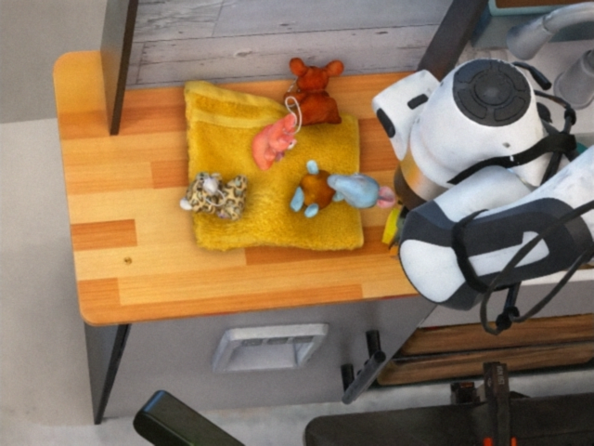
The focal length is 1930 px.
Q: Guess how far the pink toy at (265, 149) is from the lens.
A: 6.5 ft
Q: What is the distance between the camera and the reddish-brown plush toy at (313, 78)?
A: 6.6 ft
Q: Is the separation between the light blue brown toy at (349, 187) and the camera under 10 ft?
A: Yes
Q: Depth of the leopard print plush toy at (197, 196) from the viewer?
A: 6.4 ft
